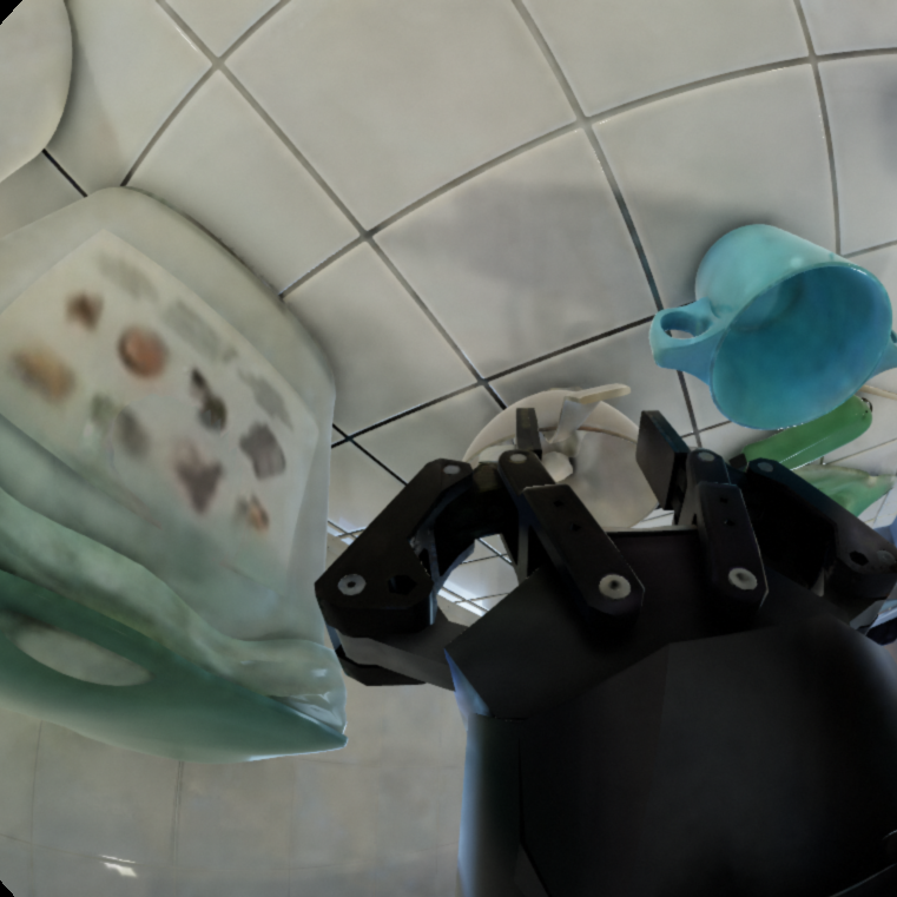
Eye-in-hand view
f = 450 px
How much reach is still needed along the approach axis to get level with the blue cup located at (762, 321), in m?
The gripper's remaining advance to be level with the blue cup located at (762, 321) is 0.072m.
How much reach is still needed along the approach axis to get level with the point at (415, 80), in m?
The gripper's remaining advance to be level with the point at (415, 80) is 0.027m.
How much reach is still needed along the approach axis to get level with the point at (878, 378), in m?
The gripper's remaining advance to be level with the point at (878, 378) is 0.092m.
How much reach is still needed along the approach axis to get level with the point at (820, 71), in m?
The gripper's remaining advance to be level with the point at (820, 71) is 0.016m.
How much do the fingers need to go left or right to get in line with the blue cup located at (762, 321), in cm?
The lateral shift required before the jaws line up with the blue cup located at (762, 321) is 11.4cm right.
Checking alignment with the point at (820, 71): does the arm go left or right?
Relative to the end effector, the point at (820, 71) falls on the right.
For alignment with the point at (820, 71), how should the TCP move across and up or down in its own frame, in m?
The alignment correction needed for the point at (820, 71) in the gripper frame is 0.105m right and 0.169m up.
